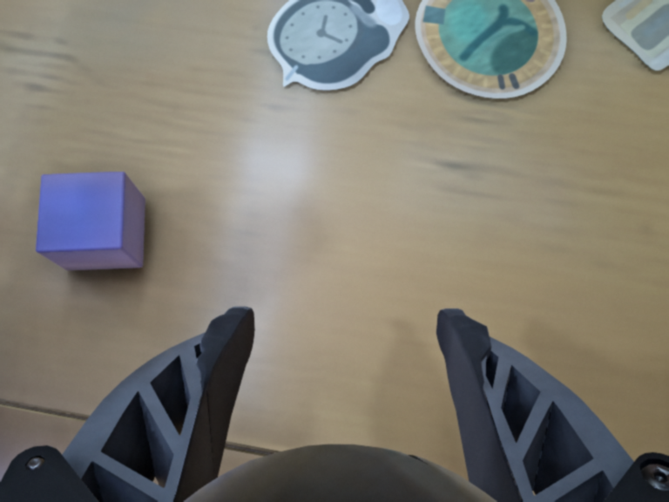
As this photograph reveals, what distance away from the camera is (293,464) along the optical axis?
3.5cm

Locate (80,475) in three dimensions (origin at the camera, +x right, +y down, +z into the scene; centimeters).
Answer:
(-4.1, 3.6, 10.8)

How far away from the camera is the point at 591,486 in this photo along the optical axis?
11.0 cm

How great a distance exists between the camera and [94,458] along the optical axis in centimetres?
11.1

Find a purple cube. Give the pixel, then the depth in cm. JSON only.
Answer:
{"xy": [84, 238], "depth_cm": 23.2}

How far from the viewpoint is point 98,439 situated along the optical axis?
0.115 m

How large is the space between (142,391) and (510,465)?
0.067 meters

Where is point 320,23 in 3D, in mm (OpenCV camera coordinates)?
(-6, -96, 285)

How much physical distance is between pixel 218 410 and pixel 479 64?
0.652 feet

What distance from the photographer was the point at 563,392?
125 millimetres

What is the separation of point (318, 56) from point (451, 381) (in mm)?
171

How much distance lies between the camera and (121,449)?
12.1 centimetres

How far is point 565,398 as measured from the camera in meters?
0.124

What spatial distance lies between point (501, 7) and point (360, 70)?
0.067 m

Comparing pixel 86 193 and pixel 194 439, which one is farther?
pixel 86 193

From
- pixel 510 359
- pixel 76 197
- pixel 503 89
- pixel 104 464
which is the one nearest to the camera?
pixel 104 464

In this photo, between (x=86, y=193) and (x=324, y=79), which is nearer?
(x=86, y=193)

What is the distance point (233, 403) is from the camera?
0.494 feet
